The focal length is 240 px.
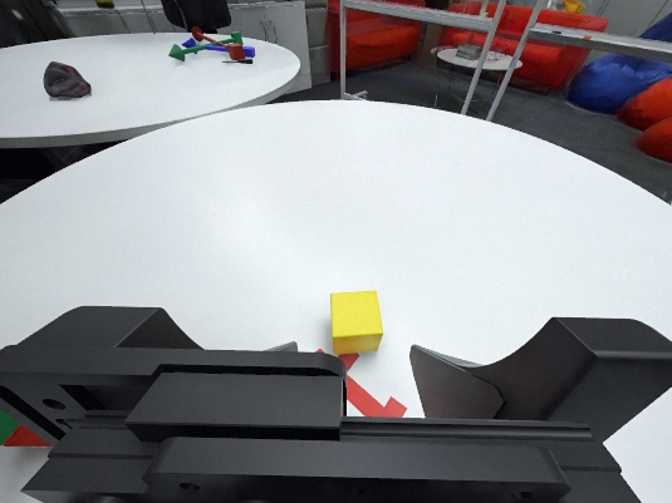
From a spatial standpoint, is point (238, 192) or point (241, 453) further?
point (238, 192)

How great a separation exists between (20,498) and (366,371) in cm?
28.9

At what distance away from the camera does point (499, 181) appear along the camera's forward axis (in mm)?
469

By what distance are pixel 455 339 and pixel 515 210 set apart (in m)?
0.295

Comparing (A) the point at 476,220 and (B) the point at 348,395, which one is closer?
(B) the point at 348,395

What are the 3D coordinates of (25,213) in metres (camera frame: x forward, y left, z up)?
(0.433, 0.486, 0.053)

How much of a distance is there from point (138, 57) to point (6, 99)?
484mm

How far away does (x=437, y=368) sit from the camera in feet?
0.335

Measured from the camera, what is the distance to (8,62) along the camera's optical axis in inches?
39.57

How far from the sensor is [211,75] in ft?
3.002

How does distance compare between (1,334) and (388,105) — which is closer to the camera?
(1,334)

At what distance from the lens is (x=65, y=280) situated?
0.338 metres

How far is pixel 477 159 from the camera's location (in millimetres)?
525

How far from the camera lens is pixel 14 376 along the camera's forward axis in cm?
4.0

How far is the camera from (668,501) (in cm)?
15.7

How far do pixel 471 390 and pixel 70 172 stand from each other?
723 millimetres

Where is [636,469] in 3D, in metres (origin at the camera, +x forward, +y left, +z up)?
(0.171, -0.264, -0.192)
